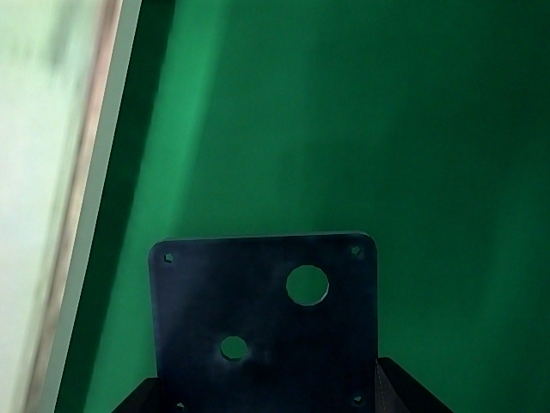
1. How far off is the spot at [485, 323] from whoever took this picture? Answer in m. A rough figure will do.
0.16 meters
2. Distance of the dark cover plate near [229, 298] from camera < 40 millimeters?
No
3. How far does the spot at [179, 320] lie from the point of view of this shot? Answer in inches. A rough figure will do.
4 inches
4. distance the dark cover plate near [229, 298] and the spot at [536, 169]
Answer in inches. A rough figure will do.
4 inches
